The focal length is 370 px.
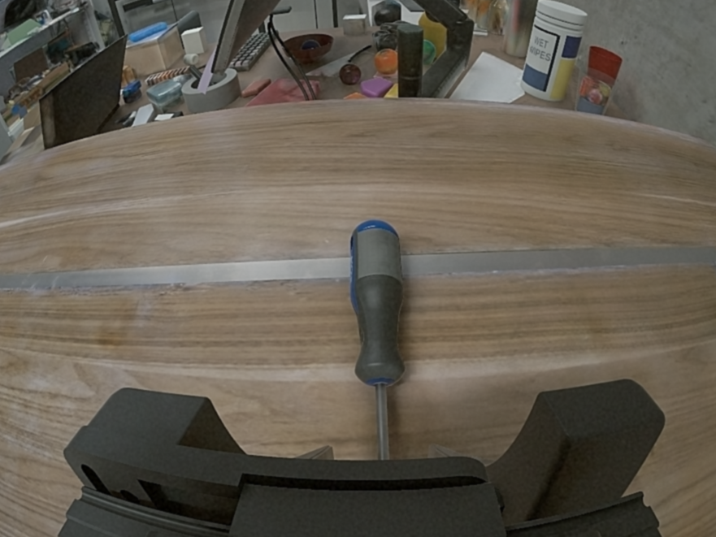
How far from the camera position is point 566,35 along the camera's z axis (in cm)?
53.4

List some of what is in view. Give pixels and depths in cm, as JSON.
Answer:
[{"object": "screwdriver", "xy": [381, 266], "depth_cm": 22.4}, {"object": "translucent blue container", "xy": [171, 97], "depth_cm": 67.7}, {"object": "laptop", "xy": [75, 118], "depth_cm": 54.7}, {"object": "wipes canister", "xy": [553, 80], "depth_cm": 61.6}]

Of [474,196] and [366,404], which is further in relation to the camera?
[474,196]

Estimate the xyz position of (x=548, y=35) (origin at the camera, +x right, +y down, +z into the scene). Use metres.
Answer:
(0.368, -0.457, 0.552)

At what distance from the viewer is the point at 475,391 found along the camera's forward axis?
0.675ft

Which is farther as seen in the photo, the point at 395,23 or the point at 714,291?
the point at 395,23

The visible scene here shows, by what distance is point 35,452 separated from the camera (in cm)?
17.7

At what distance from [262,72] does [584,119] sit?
69.6cm

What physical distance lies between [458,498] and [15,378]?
1.191ft

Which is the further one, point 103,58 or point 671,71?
point 103,58

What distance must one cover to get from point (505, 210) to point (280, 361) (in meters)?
0.217

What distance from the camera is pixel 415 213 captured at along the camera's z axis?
296 millimetres

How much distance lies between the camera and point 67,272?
0.278m

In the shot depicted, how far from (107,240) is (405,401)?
304mm

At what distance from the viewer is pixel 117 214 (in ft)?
1.050

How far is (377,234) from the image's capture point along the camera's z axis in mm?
237

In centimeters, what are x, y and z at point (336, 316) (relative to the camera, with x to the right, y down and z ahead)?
(-1.5, 3.2, 24.3)

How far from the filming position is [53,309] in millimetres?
253
